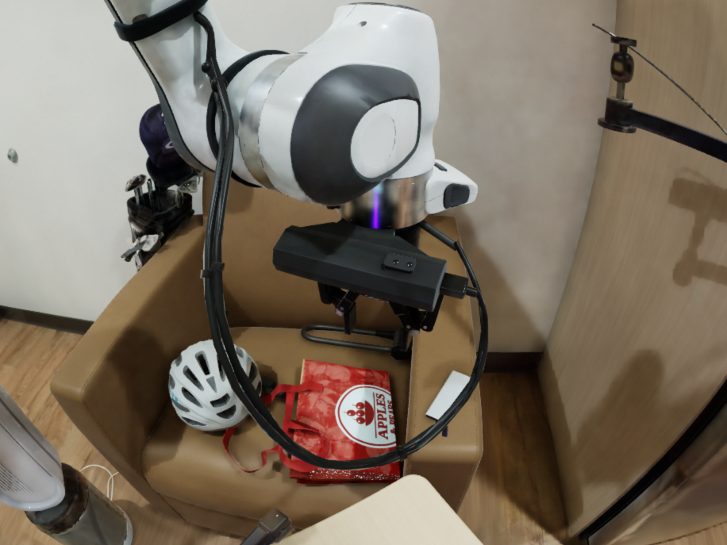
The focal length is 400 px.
deeper object, the point at 519,508 vs the white tower fan at 72,508:
the point at 519,508
deeper object, the point at 178,105 vs the point at 556,487:
the point at 556,487
deeper object, the point at 572,186 vs the point at 594,22:
the point at 572,186
the point at 313,220 z distance from camera:
0.950 meters
Distance (the white tower fan at 72,508, the point at 594,22):
1.772 meters
